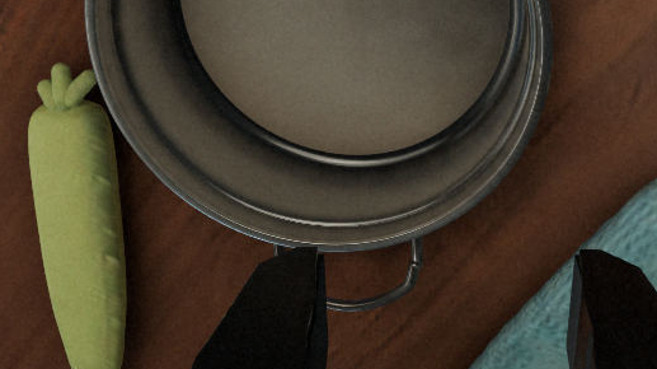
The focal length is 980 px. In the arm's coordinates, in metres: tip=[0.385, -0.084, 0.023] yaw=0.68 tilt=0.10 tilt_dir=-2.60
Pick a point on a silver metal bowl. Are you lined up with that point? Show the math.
Silver metal bowl: pixel (238, 8)
Where the gripper would land: (464, 206)
Offset right in the picture ≈ -0.058 m
Offset up in the picture ≈ 0.034 m
Picture right, in the arm's axes = (cos(yaw), sin(yaw)) = (cos(0.68), sin(0.68)) = (0.778, 0.629)
Picture up, in the arm's axes = (-sin(yaw), cos(yaw)) = (-0.629, 0.778)
Move = offset right × picture right + offset up × picture up = -0.058 × (0.778, 0.629) + 0.034 × (-0.629, 0.778) = (-0.067, -0.010) m
Target = tip + move = (0.385, -0.084) + (-0.067, -0.010) = (0.318, -0.094) m
Length of the move = √((-0.067)² + (-0.010)²) = 0.068 m
Lined up (within 0.02 m)? 0.068 ≥ 0.02, so no
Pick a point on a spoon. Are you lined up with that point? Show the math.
Spoon: pixel (83, 314)
Where the gripper would land: (464, 206)
Offset right in the picture ≈ -0.104 m
Offset up in the picture ≈ -0.049 m
Picture right, in the arm's axes = (cos(yaw), sin(yaw)) = (cos(0.68), sin(0.68)) = (0.778, 0.629)
Picture up, in the arm's axes = (-sin(yaw), cos(yaw)) = (-0.629, 0.778)
Move = offset right × picture right + offset up × picture up = -0.104 × (0.778, 0.629) + (-0.049) × (-0.629, 0.778) = (-0.050, -0.104) m
Target = tip + move = (0.385, -0.084) + (-0.050, -0.104) = (0.335, -0.188) m
Length of the move = √((-0.050)² + (-0.104)²) = 0.115 m
Lined up (within 0.02 m)? 0.115 ≥ 0.02, so no
